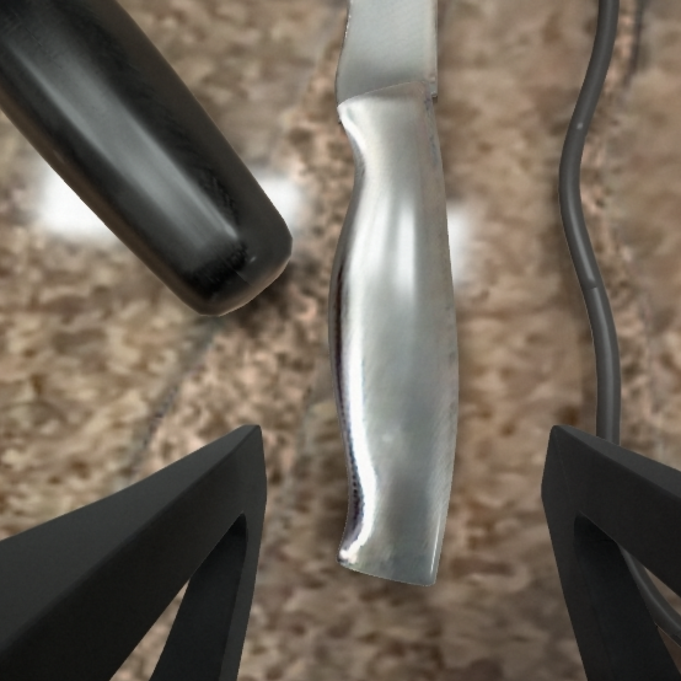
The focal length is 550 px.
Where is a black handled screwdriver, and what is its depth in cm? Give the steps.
Location: (178, 224)
Endpoints: (61, 178), (181, 78)
Span in pixels = sqrt((181 - 61)^2 + (178 - 78)^2) = 156 px
Physical span: about 3.0 cm
Depth = focal length * physical span / span in pixels = 550 * 3.0 / 156 = 10.6 cm
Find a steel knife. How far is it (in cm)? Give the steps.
Location: (406, 271)
Endpoints: (328, 294), (453, 290)
Span in pixels = sqrt((453 - 328)^2 + (294 - 290)^2) = 125 px
Physical span: about 2.7 cm
Depth = focal length * physical span / span in pixels = 550 * 2.7 / 125 = 11.9 cm
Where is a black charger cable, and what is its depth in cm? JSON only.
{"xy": [605, 371], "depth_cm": 11.8}
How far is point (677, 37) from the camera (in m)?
0.127
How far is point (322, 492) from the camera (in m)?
0.128
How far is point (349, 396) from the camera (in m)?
0.120
